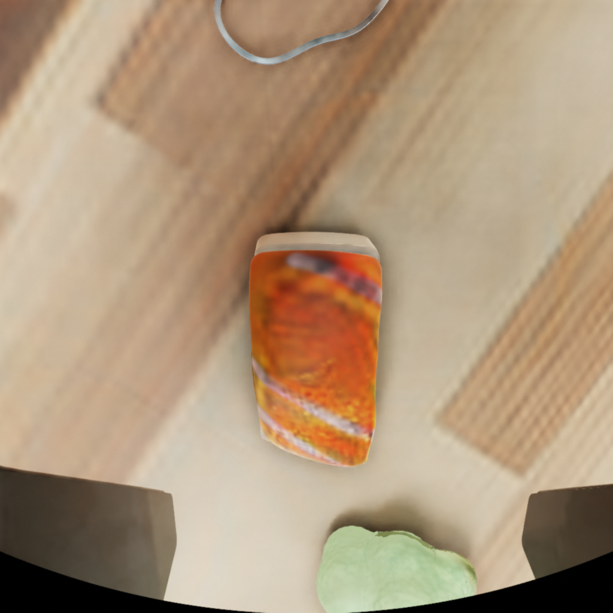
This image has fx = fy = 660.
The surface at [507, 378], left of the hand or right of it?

right

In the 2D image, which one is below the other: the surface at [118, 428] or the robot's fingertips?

The robot's fingertips

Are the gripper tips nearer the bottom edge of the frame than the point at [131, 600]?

Nope

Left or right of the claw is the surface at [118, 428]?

left

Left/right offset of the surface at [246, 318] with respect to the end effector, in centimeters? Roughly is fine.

left by 2

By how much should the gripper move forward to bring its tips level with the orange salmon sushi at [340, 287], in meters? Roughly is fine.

0.04

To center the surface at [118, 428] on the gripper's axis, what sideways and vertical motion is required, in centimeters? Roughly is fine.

left by 6; down by 2

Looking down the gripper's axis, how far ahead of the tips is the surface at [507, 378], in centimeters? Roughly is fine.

6

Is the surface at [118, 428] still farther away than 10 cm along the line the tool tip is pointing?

Nope

